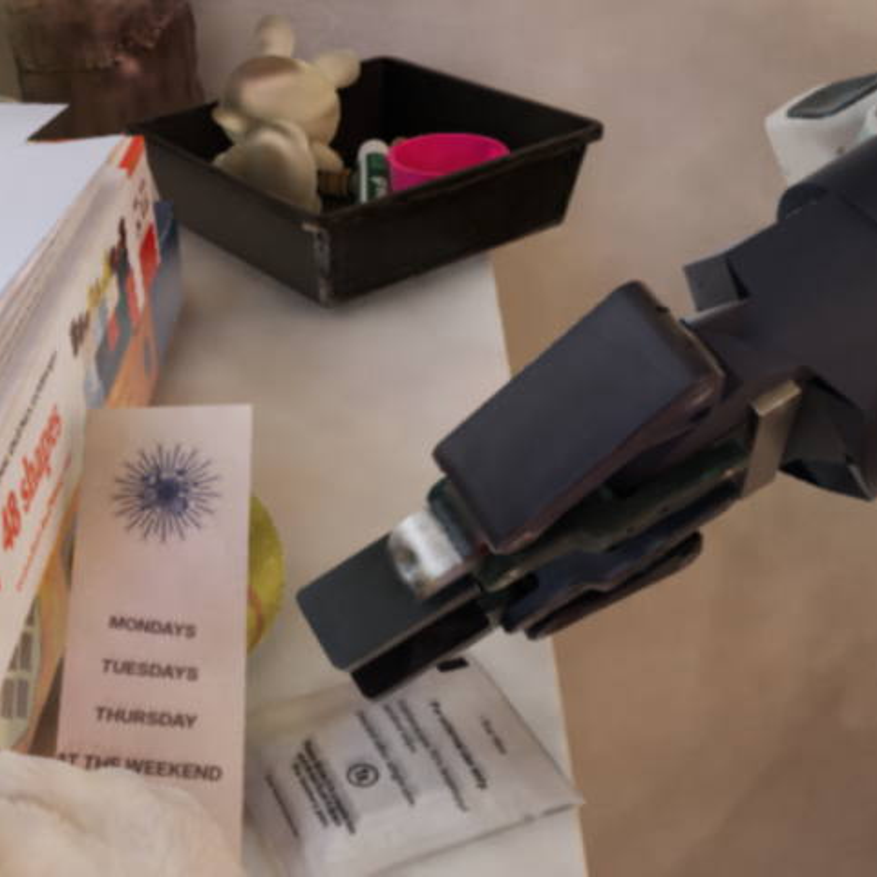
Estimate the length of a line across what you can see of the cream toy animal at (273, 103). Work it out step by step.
Actual size ≈ 6.1 cm
Endpoints: (226, 80), (335, 133)
Size in the image = √((335 − 226)² + (133 − 80)²) = 121 px
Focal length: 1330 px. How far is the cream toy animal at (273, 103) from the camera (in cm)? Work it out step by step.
Depth = focal length × actual size ÷ size in the image = 1330 × 6.1 ÷ 121 = 67.0 cm
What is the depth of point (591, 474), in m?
0.271
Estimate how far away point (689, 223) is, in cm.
88.1
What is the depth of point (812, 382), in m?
0.299
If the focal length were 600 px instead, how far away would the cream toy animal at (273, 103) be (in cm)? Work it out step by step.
Depth = focal length × actual size ÷ size in the image = 600 × 6.1 ÷ 121 = 30.2 cm
